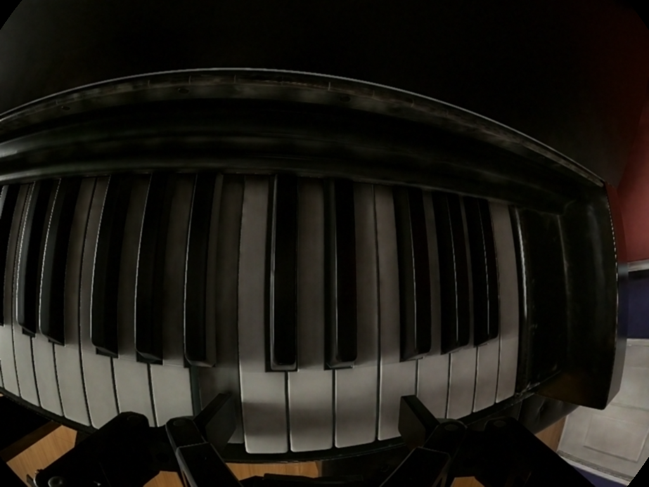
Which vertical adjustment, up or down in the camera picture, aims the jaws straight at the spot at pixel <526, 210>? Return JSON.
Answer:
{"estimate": "up"}
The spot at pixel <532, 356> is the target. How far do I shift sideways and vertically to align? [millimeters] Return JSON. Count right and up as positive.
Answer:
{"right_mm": 158, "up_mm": 7}
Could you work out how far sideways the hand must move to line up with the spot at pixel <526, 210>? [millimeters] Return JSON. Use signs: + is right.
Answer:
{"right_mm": 159}
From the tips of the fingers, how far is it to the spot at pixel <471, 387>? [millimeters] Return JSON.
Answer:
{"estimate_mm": 99}
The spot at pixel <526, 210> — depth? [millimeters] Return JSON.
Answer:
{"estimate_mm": 164}
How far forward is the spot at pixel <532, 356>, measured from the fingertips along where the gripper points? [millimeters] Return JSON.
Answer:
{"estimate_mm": 14}
